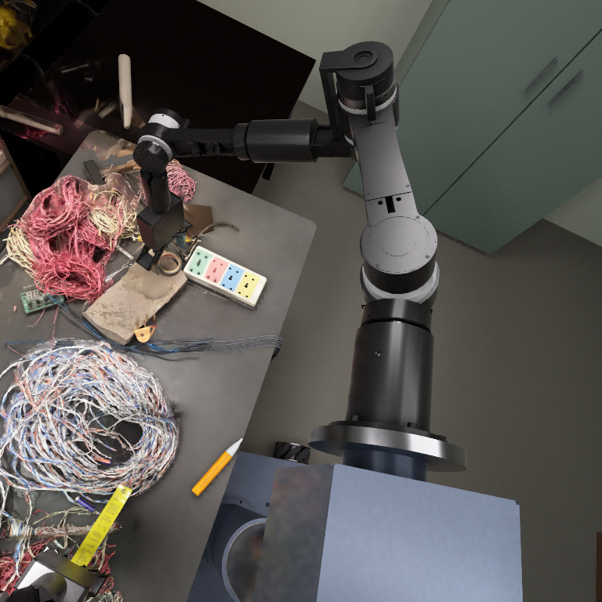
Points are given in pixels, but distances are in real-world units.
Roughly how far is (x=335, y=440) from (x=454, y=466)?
0.129m

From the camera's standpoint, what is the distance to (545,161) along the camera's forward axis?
1.785 meters

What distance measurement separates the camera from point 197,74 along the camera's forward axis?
1.455 meters

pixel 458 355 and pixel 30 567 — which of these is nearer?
pixel 30 567

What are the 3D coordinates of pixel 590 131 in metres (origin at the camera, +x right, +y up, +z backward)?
(1.073, 0.628, -1.621)

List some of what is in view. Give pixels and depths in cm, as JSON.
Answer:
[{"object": "yellow printed strip", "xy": [92, 547], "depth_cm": 83.8}, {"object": "power strip", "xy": [237, 282], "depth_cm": 112.4}, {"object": "tangled wire coil", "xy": [39, 404], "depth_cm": 90.0}, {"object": "grey stone slab", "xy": [119, 322], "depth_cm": 101.7}]

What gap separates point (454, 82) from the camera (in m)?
1.624

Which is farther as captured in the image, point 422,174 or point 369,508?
point 422,174

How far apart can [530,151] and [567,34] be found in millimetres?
466

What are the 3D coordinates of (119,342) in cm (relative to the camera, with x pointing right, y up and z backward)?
(-42.4, -9.6, -102.3)

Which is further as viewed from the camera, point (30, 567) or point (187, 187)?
point (187, 187)

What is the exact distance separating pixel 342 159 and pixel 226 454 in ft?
6.098

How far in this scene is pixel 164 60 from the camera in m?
1.439

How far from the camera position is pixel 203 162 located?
1335 millimetres

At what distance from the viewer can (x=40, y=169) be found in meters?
1.791

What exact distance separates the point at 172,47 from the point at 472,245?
171.8cm

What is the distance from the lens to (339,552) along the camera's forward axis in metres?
0.339

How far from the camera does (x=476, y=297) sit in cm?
230.8
